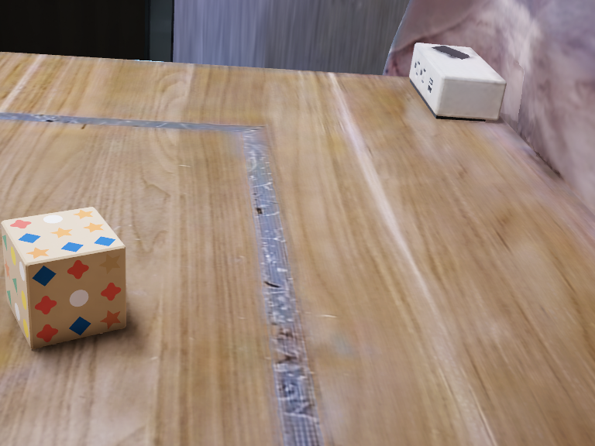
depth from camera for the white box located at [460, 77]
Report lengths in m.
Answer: Around 0.881 m.
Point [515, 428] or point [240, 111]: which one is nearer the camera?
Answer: Point [515, 428].
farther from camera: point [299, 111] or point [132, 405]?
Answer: Point [299, 111].
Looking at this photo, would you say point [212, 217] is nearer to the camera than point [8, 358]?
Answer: No.
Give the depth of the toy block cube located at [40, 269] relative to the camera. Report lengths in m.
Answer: Around 0.451 m.
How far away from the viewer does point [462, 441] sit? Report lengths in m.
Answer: Around 0.432 m.
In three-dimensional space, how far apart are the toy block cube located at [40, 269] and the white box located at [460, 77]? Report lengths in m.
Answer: Around 0.560 m.
